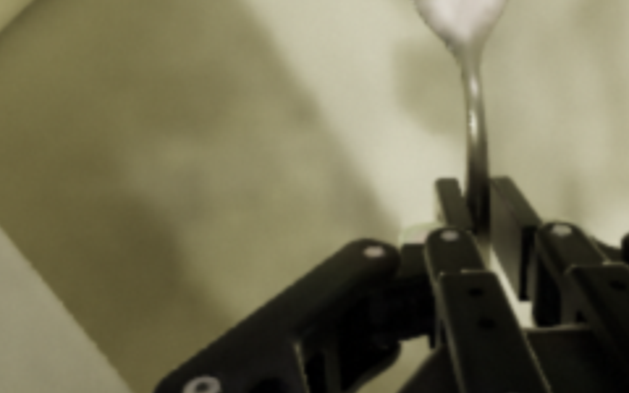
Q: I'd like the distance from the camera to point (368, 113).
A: 221 millimeters
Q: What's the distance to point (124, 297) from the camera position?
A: 320 millimeters
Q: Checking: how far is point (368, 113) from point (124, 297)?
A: 177 millimeters
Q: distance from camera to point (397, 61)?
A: 207 millimeters
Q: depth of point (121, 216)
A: 296 millimeters
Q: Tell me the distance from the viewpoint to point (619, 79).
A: 178 millimeters
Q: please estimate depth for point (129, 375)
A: 346 millimeters
